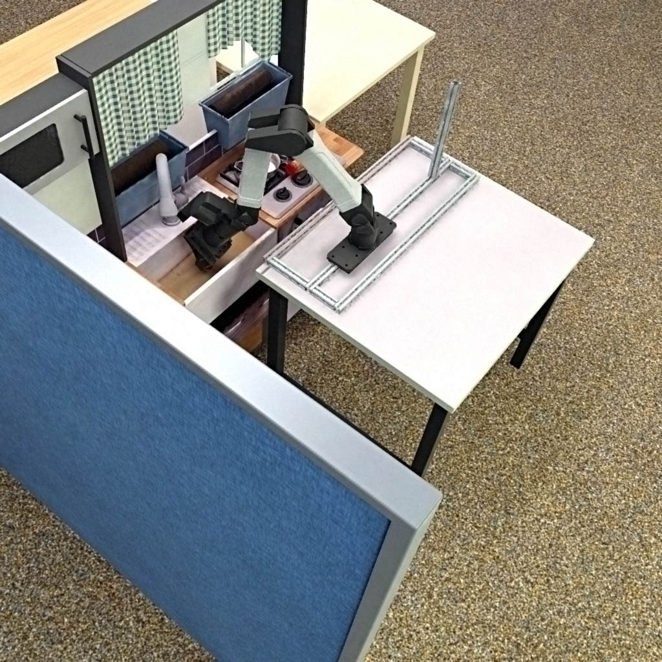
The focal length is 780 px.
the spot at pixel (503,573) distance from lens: 2.0m
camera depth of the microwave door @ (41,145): 1.5m
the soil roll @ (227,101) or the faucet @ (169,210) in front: The faucet
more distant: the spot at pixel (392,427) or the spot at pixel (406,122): The spot at pixel (406,122)
